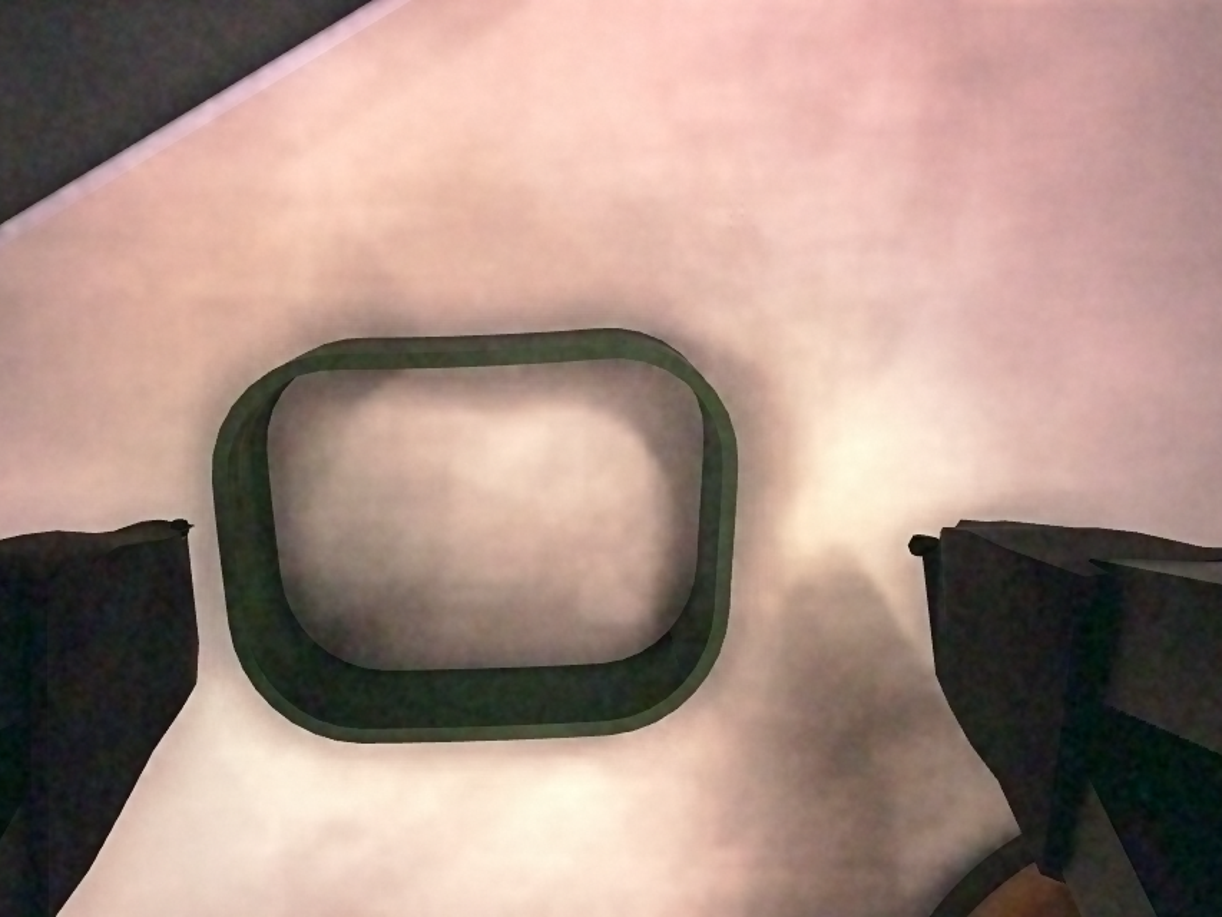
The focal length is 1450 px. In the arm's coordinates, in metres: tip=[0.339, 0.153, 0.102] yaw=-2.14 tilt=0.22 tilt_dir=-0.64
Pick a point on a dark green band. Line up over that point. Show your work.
Dark green band: at (496, 692)
Spot straight below the gripper: (554, 506)
Gap right in the picture: about -0.006 m
Gap up in the picture: about -0.017 m
Picture right, in the arm's axes = (cos(yaw), sin(yaw)) = (cos(-2.14), sin(-2.14)) = (-0.539, -0.842)
Picture up, in the arm's axes = (-sin(yaw), cos(yaw)) = (0.842, -0.539)
Move = gap right * picture right + gap up * picture up = -0.006 * (-0.539, -0.842) + (-0.017) * (0.842, -0.539) = (-0.011, 0.014) m
New position = tip + move = (0.339, 0.153) + (-0.011, 0.014) = (0.328, 0.167) m
Distance to move = sqrt((-0.011)^2 + 0.014^2) = 0.018 m
Lined up before the move (within 0.02 m)? 0.018 < 0.02, so yes
